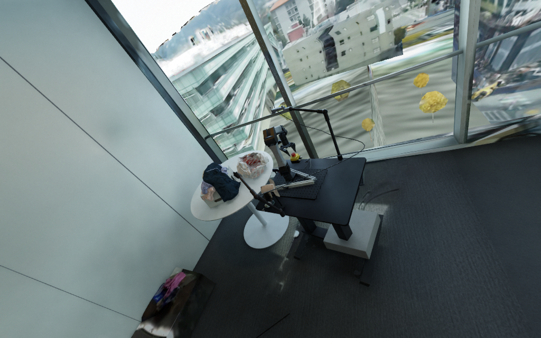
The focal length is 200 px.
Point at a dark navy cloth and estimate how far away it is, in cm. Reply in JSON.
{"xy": [226, 191], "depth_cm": 183.6}
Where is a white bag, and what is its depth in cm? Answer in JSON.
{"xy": [245, 168], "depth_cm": 202.1}
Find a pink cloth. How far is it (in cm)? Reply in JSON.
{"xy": [174, 282], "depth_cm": 216.0}
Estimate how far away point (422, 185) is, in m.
2.074
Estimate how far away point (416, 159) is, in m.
2.337
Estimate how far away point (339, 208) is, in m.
1.302
